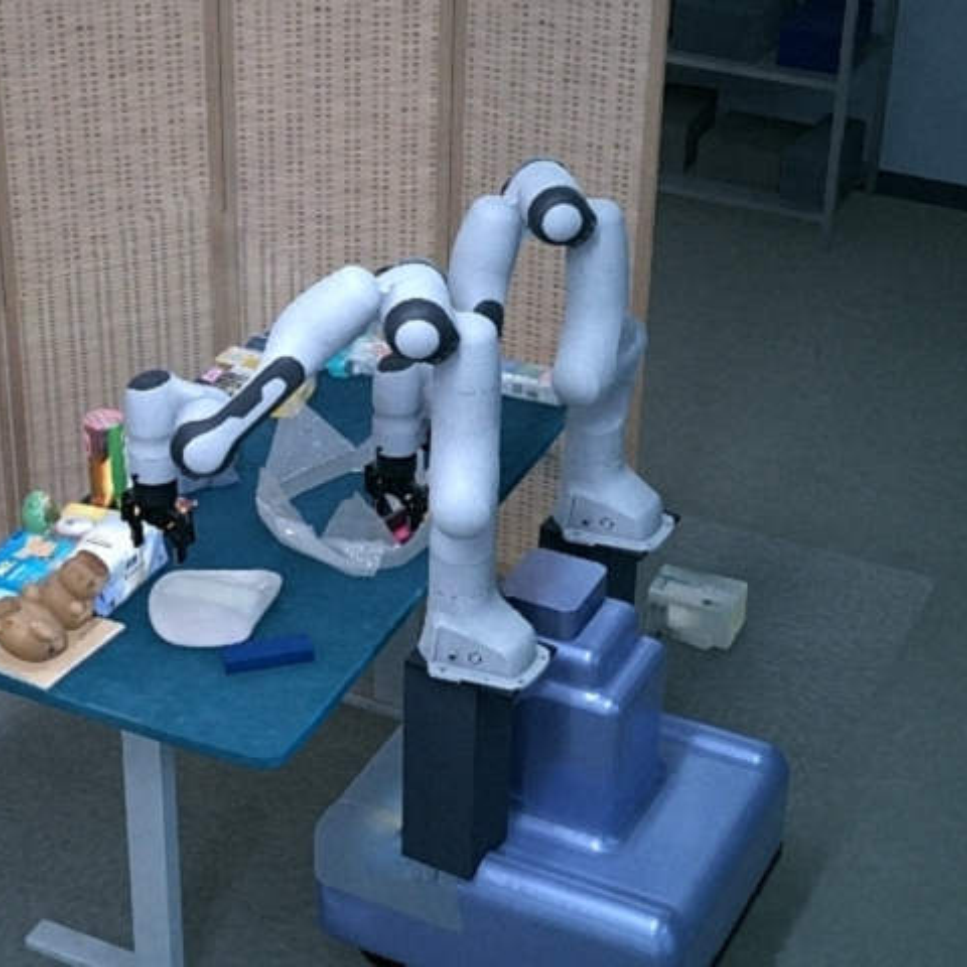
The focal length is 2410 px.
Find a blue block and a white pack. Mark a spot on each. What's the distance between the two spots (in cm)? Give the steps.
Blue block: pixel (232, 657), depth: about 406.7 cm
White pack: pixel (176, 607), depth: about 417.8 cm
Offset across the image: about 12.7 cm
Depth offset = 417.8 - 406.7 = 11.1 cm
Total distance = sqrt(offset across the image^2 + depth offset^2) = sqrt(12.7^2 + 11.1^2) = 16.9 cm
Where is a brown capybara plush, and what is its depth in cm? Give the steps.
Pixel: (73, 599)
Opposite edges: (0, 645), (104, 580)
Size in pixels = sqrt((104 - 0)^2 + (645 - 580)^2) = 123 px
Physical size: about 21.2 cm
Depth = focal length * physical size / size in pixels = 2410 * 21.2 / 123 = 415.4 cm
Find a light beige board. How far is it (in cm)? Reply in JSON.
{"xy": [85, 645], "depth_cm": 414.0}
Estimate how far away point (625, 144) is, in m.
4.96
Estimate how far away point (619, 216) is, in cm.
414.6
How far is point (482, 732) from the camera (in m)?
4.12
